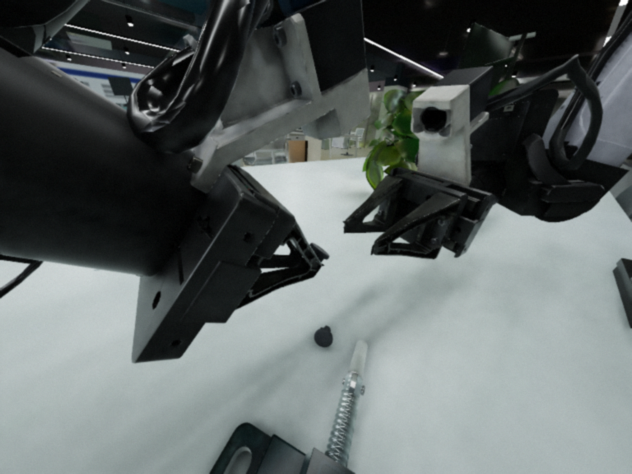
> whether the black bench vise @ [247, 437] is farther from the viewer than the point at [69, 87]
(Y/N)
Y
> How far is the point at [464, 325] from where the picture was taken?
~23.0 cm
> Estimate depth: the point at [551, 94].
~18.1 cm
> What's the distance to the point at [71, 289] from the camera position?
~24.5 cm
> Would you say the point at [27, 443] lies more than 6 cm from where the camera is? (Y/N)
Y
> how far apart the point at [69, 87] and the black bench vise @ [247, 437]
~19.3 cm
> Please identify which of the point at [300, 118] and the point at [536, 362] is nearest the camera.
the point at [300, 118]
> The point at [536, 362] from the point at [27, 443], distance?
~41.7 cm
